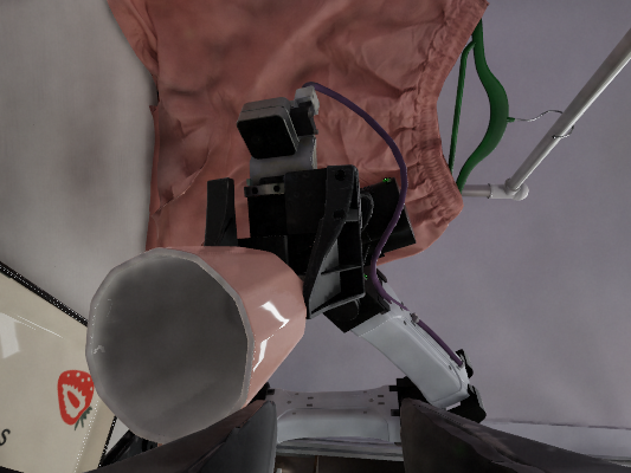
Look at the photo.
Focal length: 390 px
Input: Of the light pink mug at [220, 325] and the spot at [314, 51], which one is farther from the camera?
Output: The spot at [314, 51]
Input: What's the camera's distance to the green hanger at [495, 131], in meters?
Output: 0.519 m
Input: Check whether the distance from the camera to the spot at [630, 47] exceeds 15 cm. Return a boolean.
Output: True
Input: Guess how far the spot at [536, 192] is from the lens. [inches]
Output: 32.2 in
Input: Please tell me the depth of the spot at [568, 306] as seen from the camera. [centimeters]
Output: 84.7 cm
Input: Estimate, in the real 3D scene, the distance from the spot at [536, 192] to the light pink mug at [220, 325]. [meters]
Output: 0.778 m
